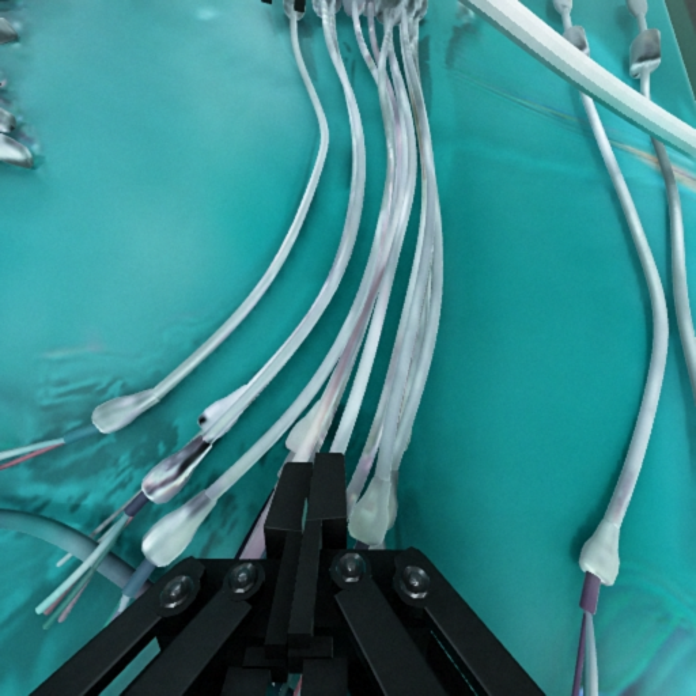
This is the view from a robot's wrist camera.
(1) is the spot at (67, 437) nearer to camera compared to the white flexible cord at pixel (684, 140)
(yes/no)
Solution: yes
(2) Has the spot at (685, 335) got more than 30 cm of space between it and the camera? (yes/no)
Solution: no
